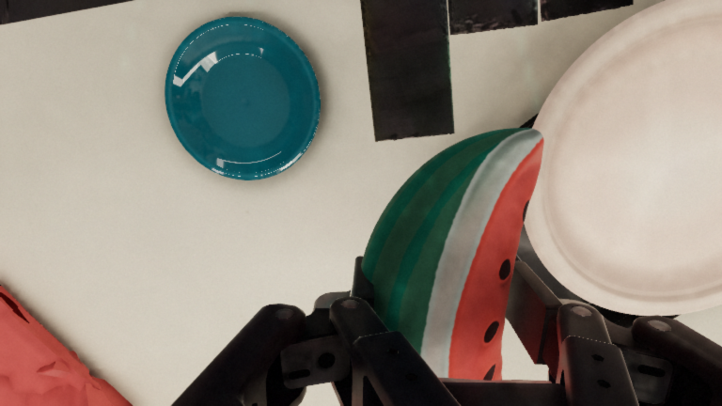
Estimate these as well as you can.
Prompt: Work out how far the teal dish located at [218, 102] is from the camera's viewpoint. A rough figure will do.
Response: 0.26 m.

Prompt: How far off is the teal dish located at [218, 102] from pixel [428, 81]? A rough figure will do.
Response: 0.13 m.

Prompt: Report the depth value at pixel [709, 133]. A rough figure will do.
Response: 0.22 m.

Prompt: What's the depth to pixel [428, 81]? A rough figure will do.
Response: 0.25 m.

